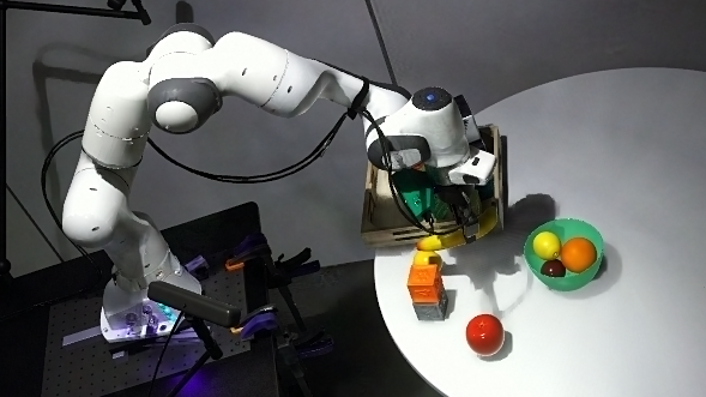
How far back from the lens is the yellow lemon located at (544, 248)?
About 6.6 feet from the camera.

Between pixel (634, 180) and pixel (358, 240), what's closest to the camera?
Pixel (634, 180) is nearer the lens.

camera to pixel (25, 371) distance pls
That's 7.3 feet.

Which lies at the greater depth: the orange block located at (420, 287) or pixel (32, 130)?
Pixel (32, 130) is more distant.

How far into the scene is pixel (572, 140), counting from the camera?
It's 7.6 feet away.

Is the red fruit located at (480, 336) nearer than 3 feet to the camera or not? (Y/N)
N

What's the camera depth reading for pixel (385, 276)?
Looks like 7.2 feet.

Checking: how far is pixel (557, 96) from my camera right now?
Roughly 8.0 feet.

